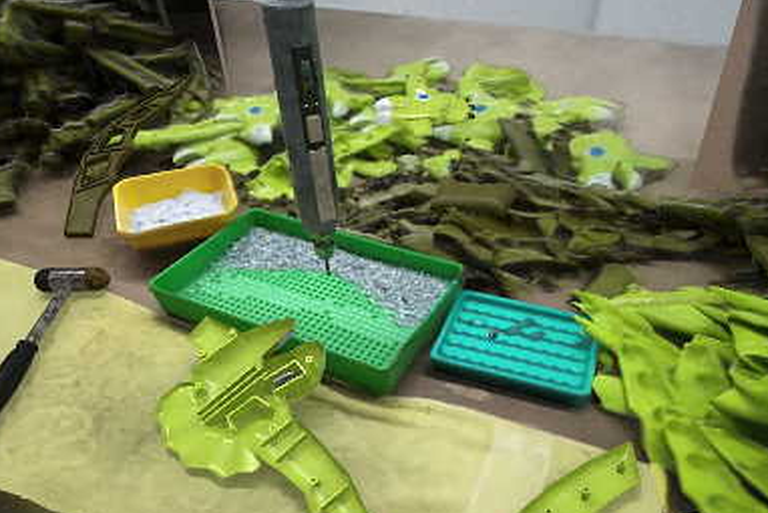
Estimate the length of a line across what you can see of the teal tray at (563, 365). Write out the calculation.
True span ≈ 13.0 cm
Edges: (442, 326), (595, 365)
Span in pixels = √((595 − 442)² + (365 − 326)²) = 158 px
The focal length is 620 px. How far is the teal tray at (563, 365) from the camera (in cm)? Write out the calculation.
Depth = focal length × true span / span in pixels = 620 × 13.0 / 158 = 51.0 cm
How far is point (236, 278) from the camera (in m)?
0.60
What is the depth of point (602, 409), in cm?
47.4
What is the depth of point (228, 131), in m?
0.79
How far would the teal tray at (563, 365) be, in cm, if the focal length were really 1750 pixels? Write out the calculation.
Depth = focal length × true span / span in pixels = 1750 × 13.0 / 158 = 144.0 cm
